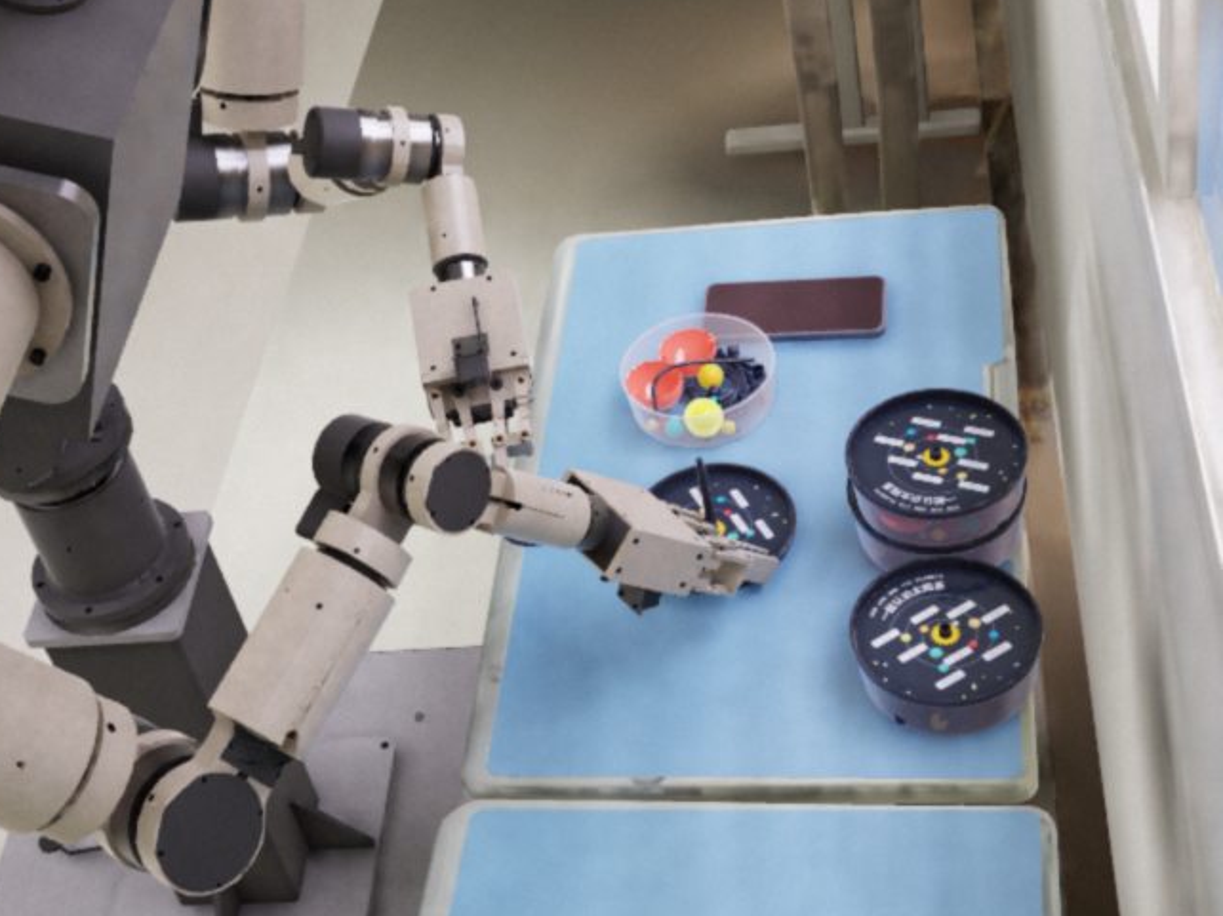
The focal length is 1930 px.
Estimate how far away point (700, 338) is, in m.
1.625
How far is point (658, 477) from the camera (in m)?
1.535
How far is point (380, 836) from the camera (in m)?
1.853
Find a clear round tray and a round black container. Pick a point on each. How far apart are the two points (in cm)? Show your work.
Clear round tray: pixel (701, 429), depth ≈ 153.4 cm
Round black container: pixel (919, 635), depth ≈ 131.5 cm
Difference across the image ≈ 17.6 cm
Depth difference = 153.4 - 131.5 = 21.9 cm
Total distance = √(difference across the image² + depth difference²) = √(17.6² + 21.9²) = 28.1 cm
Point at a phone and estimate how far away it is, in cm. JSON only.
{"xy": [839, 299], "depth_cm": 163.9}
